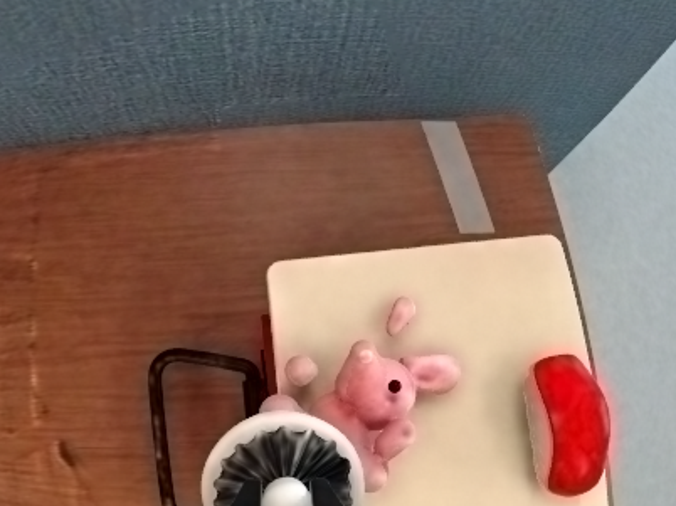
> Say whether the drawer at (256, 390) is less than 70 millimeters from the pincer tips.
No
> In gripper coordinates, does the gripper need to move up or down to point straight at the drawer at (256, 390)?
Down
